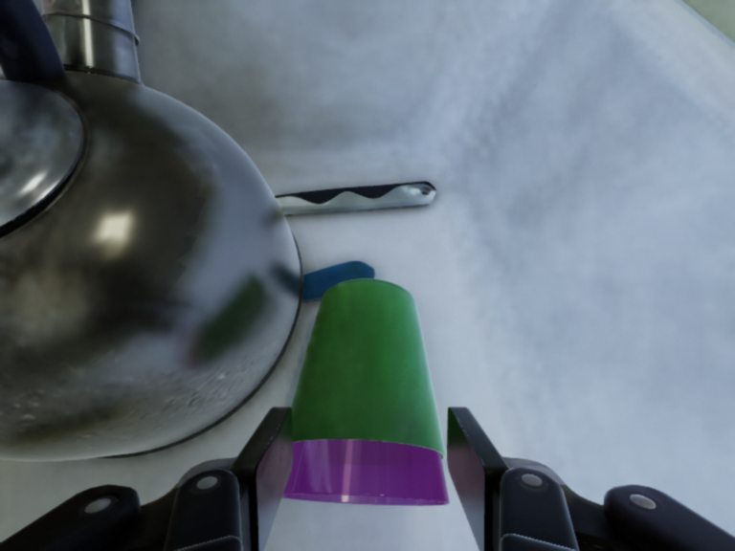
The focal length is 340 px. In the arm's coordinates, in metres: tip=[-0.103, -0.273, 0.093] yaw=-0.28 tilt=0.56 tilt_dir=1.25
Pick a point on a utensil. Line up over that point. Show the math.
Utensil: at (388, 195)
Going straight down, the gripper lands at: (368, 433)
Error right in the image ≈ 0.017 m
Error up in the image ≈ 0.180 m
Image right, in the arm's axes = (cos(yaw), sin(yaw)) = (cos(-0.28), sin(-0.28)) = (0.961, -0.276)
Image up, in the arm's axes = (-sin(yaw), cos(yaw)) = (0.276, 0.961)
Move = error right × image right + error up × image up = 0.017 × (0.961, -0.276) + 0.180 × (0.276, 0.961) = (0.066, 0.168) m
Goal = tip + move = (-0.103, -0.273) + (0.066, 0.168) = (-0.037, -0.105) m
Length of the move = √(0.066² + 0.168²) = 0.180 m
Lined up before the move (within 0.02 m)? 0.180 ≥ 0.02, so no
